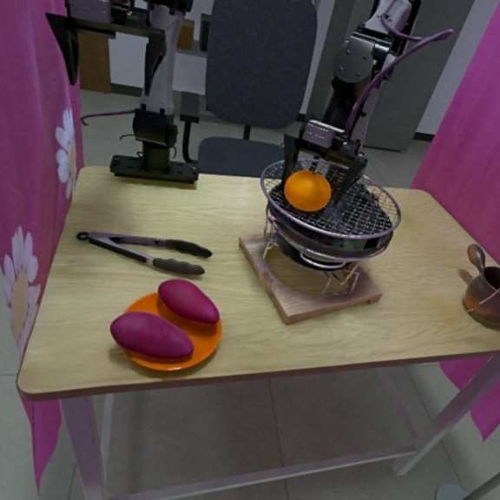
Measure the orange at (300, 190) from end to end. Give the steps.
Physical size ≈ 7.3 cm
Opposite edges: (284, 190), (330, 190)
Apparent size = 330 - 284 = 46 px
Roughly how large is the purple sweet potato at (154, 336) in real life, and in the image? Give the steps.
Physical size ≈ 11.8 cm
Opposite edges: (111, 323), (194, 348)
Apparent size = sqrt((194 - 111)^2 + (348 - 323)^2) = 87 px
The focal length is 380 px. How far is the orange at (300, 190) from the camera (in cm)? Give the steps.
Distance from the camera = focal length * physical size / apparent size = 380 * 7.3 / 46 = 60.3 cm
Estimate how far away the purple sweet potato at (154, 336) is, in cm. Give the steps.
Distance from the camera = focal length * physical size / apparent size = 380 * 11.8 / 87 = 51.5 cm
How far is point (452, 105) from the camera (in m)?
1.14
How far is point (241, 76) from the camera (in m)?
1.69
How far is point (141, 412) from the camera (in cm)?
122.8
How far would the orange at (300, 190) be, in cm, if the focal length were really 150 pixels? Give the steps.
Distance from the camera = focal length * physical size / apparent size = 150 * 7.3 / 46 = 23.8 cm
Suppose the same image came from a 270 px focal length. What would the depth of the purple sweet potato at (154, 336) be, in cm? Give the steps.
Distance from the camera = focal length * physical size / apparent size = 270 * 11.8 / 87 = 36.6 cm
